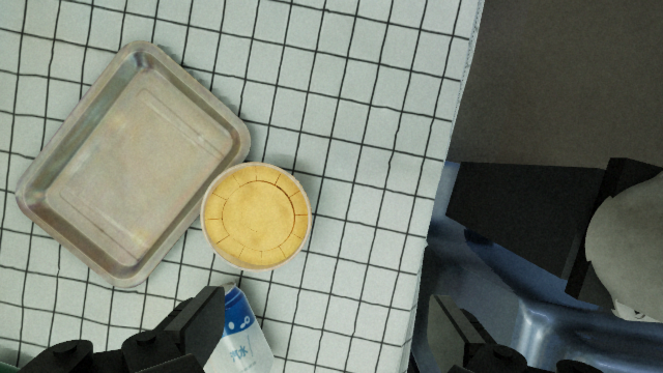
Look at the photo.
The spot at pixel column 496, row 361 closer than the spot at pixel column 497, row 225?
yes
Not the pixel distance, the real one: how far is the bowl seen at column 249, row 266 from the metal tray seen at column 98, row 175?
21.8 centimetres
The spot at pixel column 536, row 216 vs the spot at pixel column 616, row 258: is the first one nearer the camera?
no
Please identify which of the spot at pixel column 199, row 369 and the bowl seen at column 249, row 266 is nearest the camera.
the spot at pixel column 199, row 369
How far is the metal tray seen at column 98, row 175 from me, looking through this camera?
40.2 centimetres
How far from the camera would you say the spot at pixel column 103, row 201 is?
40.5 centimetres
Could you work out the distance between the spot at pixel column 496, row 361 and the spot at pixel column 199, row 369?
7.7 centimetres
